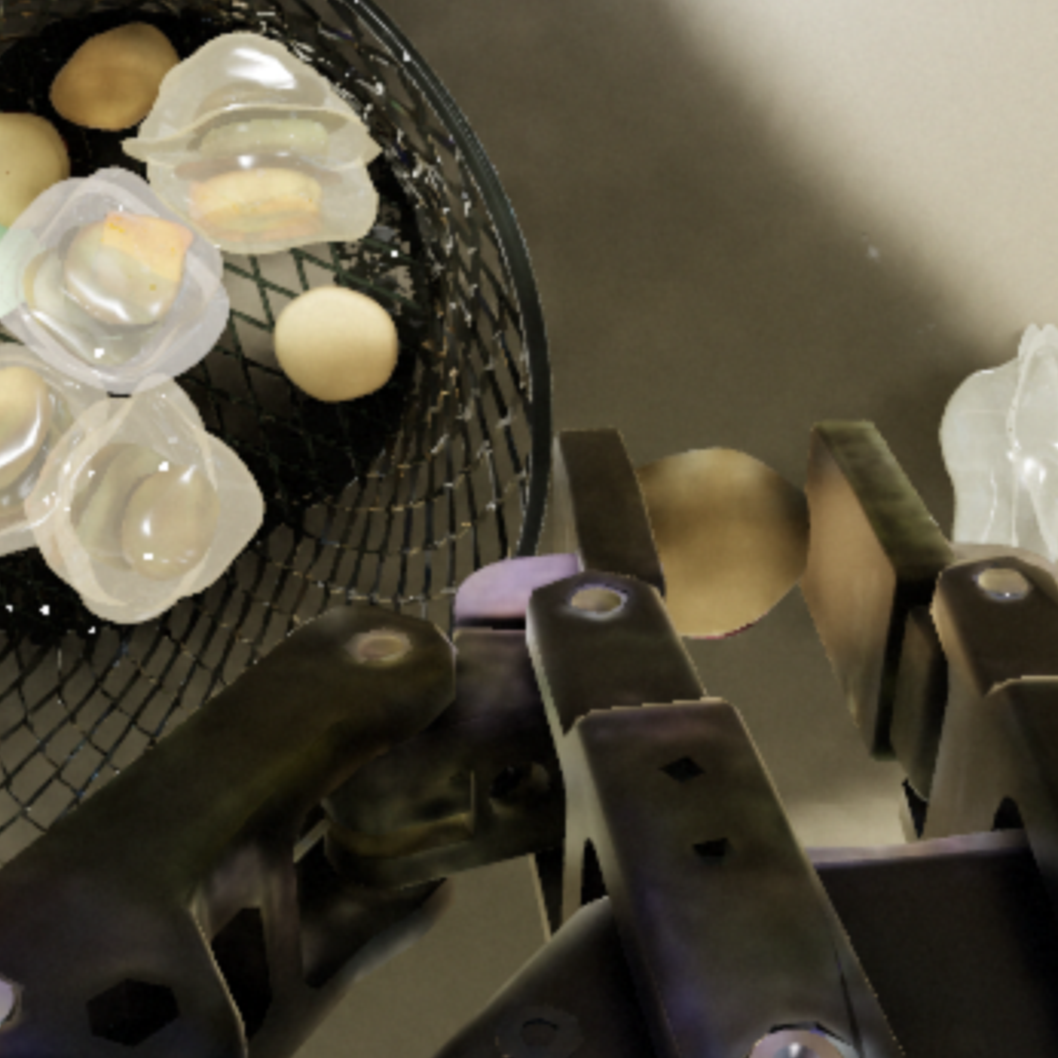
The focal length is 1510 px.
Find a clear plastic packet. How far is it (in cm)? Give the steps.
Location: (230, 172)
Edges: (171, 69), (343, 241)
Apparent span = sqrt((343 - 171)^2 + (241 - 69)^2) = 243 px
Real span ≈ 4.6 cm
Depth = focal length * real span / apparent span = 1510 * 4.6 / 243 = 28.6 cm
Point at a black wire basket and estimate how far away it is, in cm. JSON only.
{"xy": [44, 631], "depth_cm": 33.1}
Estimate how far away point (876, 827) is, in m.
0.339
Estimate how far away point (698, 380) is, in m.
0.311
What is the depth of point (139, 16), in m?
0.291
